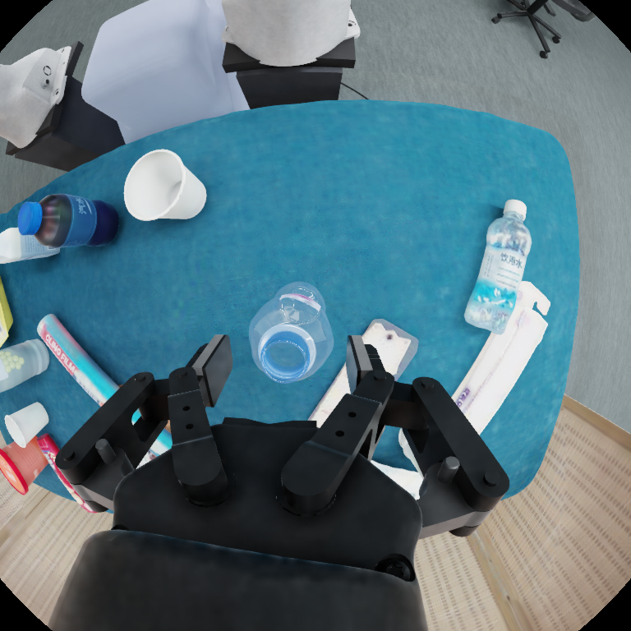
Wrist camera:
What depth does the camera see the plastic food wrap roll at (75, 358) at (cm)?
30.7 centimetres

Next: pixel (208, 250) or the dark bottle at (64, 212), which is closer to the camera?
The dark bottle at (64, 212)

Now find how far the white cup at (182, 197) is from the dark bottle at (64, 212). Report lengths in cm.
13.9 centimetres

